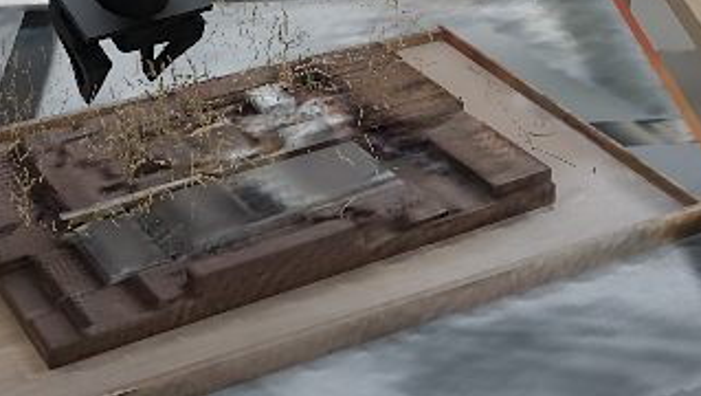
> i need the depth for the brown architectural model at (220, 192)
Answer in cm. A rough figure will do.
111
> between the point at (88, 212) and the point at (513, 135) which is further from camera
point at (513, 135)
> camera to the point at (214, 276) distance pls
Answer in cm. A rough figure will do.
101
